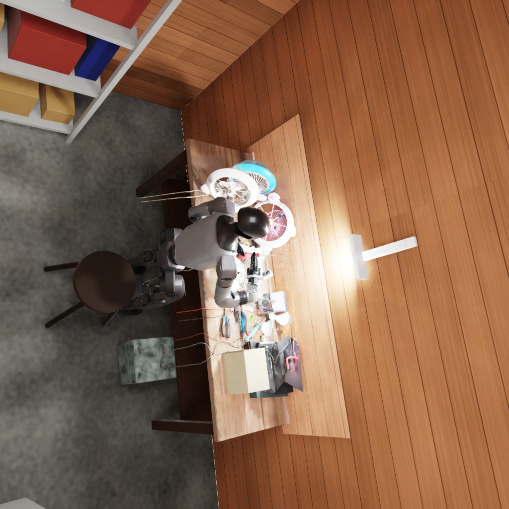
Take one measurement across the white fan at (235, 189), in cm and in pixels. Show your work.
Actual size: about 26.6 cm
Endpoints: (211, 173), (254, 201)
Apparent size = sqrt((254 - 211)^2 + (201 - 173)^2) = 51 px
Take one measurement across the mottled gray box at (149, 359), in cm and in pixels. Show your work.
Actual size: about 30.8 cm
Endpoints: (119, 362), (174, 358)
Apparent size = sqrt((174 - 119)^2 + (362 - 358)^2) = 55 px
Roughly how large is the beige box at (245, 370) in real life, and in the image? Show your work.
Actual size: about 18.9 cm
Endpoints: (243, 350), (248, 393)
Apparent size = sqrt((248 - 243)^2 + (393 - 350)^2) = 43 px
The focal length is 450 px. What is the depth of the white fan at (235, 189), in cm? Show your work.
Depth = focal length * actual size / apparent size = 450 * 26.6 / 51 = 234.7 cm
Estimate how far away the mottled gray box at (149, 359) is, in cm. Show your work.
Depth = focal length * actual size / apparent size = 450 * 30.8 / 55 = 252.0 cm
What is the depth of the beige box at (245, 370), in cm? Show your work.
Depth = focal length * actual size / apparent size = 450 * 18.9 / 43 = 197.8 cm
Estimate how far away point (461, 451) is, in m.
1.630
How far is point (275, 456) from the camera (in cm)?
236.6
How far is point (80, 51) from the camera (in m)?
2.044
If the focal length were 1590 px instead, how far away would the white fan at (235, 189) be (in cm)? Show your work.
Depth = focal length * actual size / apparent size = 1590 * 26.6 / 51 = 829.3 cm
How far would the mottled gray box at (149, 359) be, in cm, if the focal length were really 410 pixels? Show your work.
Depth = focal length * actual size / apparent size = 410 * 30.8 / 55 = 229.6 cm
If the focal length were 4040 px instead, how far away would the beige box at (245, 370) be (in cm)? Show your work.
Depth = focal length * actual size / apparent size = 4040 * 18.9 / 43 = 1775.7 cm
